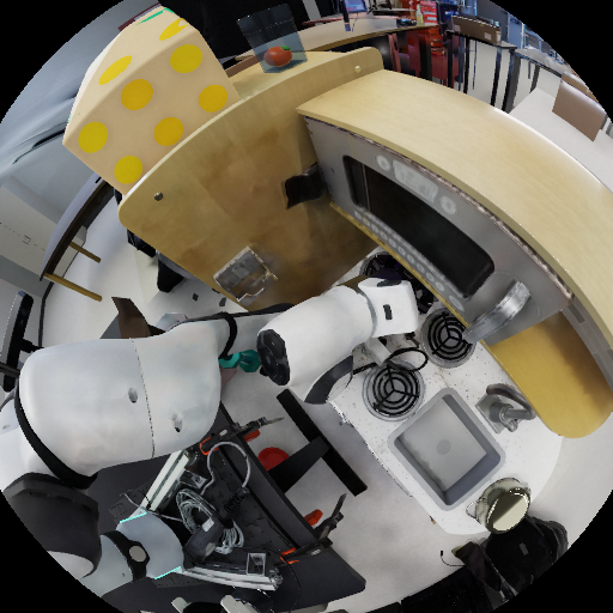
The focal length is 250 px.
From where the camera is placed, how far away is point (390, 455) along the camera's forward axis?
430 mm

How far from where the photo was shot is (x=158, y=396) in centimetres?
14.5

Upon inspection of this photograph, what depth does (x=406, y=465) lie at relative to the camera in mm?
411

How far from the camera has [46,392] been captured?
86 millimetres

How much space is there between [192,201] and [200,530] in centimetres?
54.4

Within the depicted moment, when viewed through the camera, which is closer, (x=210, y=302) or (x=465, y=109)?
(x=465, y=109)

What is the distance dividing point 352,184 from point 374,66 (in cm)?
18.3

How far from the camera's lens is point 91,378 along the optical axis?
11.4 cm

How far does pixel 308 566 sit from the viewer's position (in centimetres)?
27.1

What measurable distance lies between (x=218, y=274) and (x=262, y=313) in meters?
0.089

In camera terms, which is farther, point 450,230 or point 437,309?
point 437,309

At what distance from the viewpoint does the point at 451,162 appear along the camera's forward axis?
0.135 m

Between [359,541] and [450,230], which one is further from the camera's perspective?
[359,541]

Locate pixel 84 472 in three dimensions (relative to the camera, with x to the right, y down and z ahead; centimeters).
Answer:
(-16.5, 12.3, 9.8)

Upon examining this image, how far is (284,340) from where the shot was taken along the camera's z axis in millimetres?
253

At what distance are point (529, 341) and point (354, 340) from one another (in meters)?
0.238

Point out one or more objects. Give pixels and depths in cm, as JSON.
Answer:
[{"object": "sink basin", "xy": [460, 469], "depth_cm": 41.6}, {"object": "clear container", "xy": [266, 40], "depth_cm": 18.3}, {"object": "grey cable", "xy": [188, 525], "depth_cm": 32.7}, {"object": "silver pot", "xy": [502, 493], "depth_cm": 27.7}]

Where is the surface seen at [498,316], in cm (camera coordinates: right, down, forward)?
(14.4, 0.8, 14.5)
